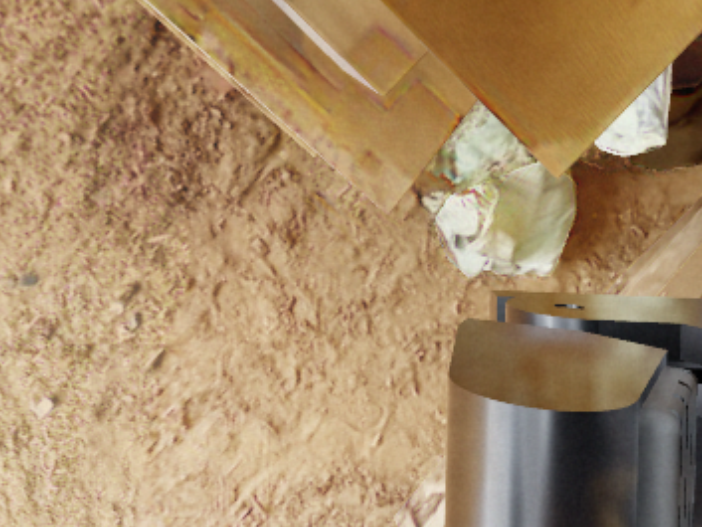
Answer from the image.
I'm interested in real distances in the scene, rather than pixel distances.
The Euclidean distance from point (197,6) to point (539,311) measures 11.3 inches.
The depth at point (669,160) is 49.4 inches.
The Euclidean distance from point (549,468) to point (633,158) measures 50.8 inches.
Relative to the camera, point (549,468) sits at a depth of 2.0 inches.
